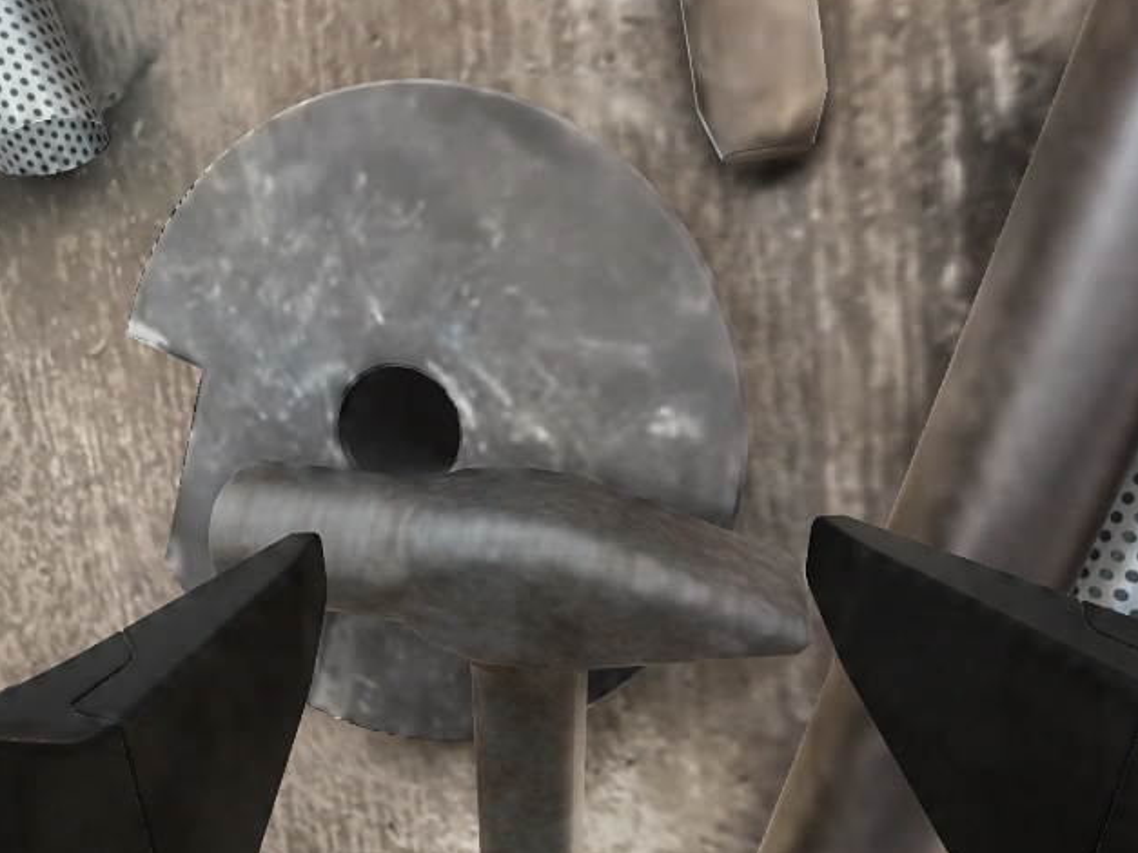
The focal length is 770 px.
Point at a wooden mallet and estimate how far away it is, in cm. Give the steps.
Location: (761, 29)
Opposite edges: (684, 20), (816, 4)
Size in the image = √((816 − 684)² + (20 − 4)²) = 133 px
True size ≈ 3.4 cm
Distance = focal length × true size / size in the image = 770 × 3.4 / 133 = 19.7 cm
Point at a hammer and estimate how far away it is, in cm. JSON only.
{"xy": [521, 532], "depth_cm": 15.8}
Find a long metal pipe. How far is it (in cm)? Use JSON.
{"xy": [1082, 378], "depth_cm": 17.2}
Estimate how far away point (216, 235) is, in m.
0.215
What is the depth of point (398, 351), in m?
0.206
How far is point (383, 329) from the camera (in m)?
0.206
